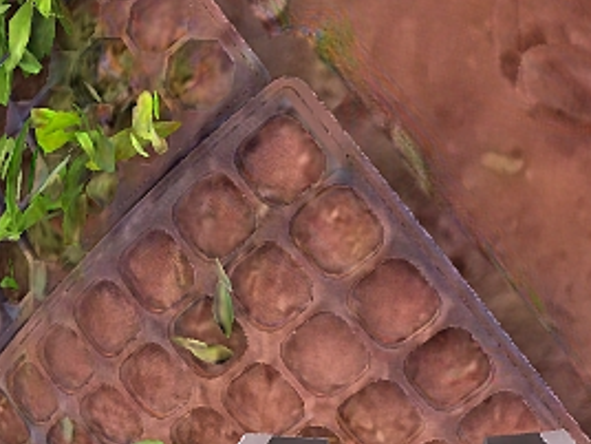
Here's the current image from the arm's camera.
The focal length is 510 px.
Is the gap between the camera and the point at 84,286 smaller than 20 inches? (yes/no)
Yes.

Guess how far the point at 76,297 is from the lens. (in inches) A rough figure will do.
Approx. 10 inches.

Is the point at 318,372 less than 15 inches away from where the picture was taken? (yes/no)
Yes.

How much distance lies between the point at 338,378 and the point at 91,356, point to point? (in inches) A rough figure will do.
Approx. 6 inches.

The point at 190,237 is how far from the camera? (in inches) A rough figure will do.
Approx. 10 inches.

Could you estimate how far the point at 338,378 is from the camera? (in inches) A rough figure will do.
Approx. 10 inches.

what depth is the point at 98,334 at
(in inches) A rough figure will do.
Approx. 11 inches.

